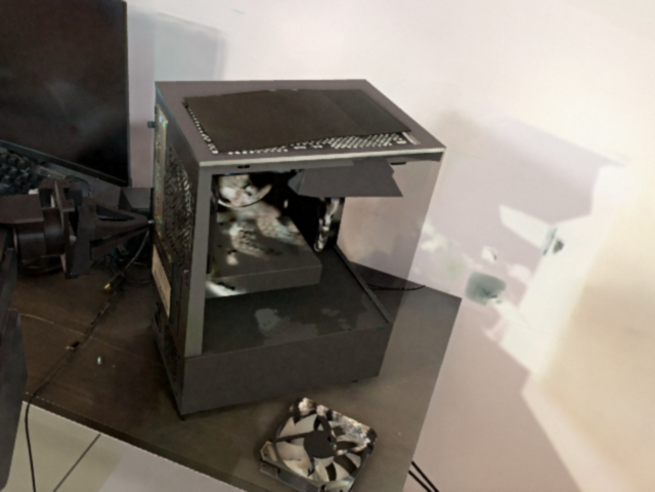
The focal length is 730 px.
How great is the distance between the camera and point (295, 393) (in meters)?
1.032

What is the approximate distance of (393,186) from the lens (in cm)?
86.5

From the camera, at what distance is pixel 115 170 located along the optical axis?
3.985 feet

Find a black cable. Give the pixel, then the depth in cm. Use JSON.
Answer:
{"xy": [115, 280], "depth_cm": 113.0}

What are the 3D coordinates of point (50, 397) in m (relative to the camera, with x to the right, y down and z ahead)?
(-0.362, 0.197, 0.953)

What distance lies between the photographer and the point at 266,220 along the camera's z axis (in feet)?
3.385

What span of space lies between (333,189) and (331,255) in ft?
0.995

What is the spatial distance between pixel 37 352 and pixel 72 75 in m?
0.429

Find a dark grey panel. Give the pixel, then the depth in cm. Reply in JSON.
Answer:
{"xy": [278, 120], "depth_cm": 83.6}

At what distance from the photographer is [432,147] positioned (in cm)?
85.4

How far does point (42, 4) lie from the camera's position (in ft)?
3.530

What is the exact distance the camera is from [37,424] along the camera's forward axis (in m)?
1.829

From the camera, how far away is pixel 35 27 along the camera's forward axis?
3.619 feet

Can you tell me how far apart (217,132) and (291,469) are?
16.36 inches

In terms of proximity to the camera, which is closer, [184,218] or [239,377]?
[184,218]

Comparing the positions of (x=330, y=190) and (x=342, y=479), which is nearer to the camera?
(x=330, y=190)

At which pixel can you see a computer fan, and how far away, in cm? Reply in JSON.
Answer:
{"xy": [305, 454], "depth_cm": 92.7}

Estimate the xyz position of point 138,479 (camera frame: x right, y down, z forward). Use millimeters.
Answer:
(-454, 559, 1750)

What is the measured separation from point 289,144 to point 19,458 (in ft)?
4.345

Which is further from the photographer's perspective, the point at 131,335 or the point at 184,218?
the point at 131,335

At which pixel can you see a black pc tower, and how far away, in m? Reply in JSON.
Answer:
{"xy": [263, 321], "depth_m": 0.972}
